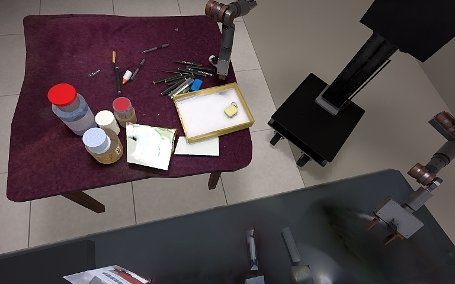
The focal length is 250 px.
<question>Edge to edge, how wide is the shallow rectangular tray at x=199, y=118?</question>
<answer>~31.1 cm</answer>
